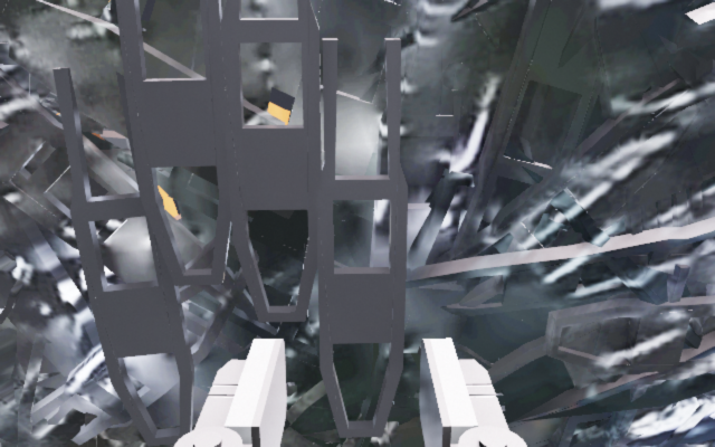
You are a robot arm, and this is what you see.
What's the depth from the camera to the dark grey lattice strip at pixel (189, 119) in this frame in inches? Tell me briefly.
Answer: Approximately 6.2 inches.
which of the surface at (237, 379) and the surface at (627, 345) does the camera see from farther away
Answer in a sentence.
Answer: It would be the surface at (627, 345).
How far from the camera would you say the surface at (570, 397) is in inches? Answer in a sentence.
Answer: It's 7.7 inches away.
